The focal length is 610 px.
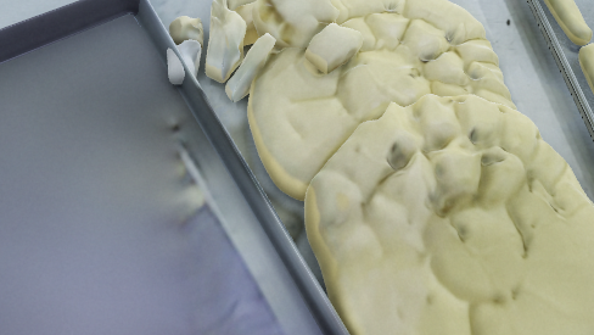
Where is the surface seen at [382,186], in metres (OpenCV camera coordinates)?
(0.092, 0.021, 0.654)

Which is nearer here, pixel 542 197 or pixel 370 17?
pixel 542 197

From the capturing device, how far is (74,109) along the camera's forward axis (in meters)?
0.78

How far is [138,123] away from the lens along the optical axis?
769 mm

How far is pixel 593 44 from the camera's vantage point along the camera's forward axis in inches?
30.94

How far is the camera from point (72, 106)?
0.78 meters

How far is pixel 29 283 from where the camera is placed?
668mm

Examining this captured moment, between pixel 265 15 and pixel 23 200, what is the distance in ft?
1.20

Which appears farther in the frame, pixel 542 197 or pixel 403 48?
pixel 403 48

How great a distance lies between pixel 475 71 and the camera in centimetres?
77.0

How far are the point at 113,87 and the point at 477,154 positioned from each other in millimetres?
464

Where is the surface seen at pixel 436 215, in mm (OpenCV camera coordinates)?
(148, 50, 651)

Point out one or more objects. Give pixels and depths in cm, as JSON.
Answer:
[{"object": "dough chunk", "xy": [222, 45], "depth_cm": 76.8}, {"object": "yellow dough strip", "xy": [575, 27], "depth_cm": 80.3}]

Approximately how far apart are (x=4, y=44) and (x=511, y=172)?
2.156ft

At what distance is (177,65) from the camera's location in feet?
2.54

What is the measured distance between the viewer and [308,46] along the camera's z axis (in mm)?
757

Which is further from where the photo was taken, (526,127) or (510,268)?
(526,127)

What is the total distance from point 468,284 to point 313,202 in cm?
18.0
